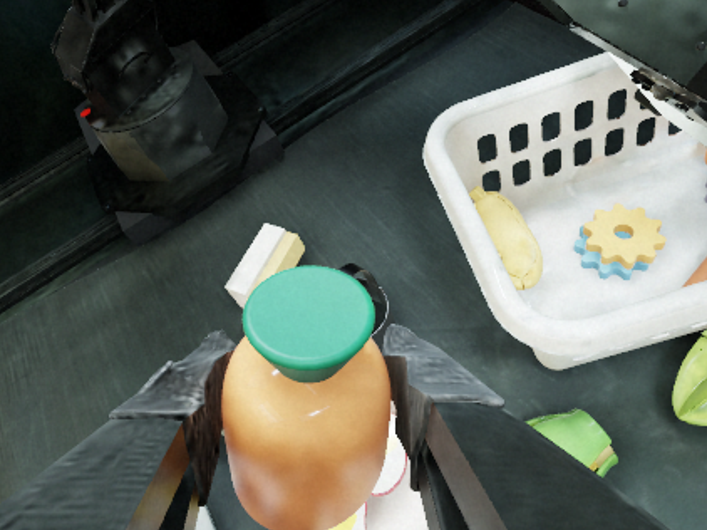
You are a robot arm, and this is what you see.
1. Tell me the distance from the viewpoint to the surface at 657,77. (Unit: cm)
Its depth is about 22.5 cm.
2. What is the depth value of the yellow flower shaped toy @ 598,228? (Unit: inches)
Close to 16.8 in.
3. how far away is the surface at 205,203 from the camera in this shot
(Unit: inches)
I'd say 22.7 in.
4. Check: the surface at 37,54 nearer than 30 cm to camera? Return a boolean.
False
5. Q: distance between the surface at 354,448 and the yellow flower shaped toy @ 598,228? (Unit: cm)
It's about 38.1 cm.
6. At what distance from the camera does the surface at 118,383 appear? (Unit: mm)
Estimated at 481 mm.
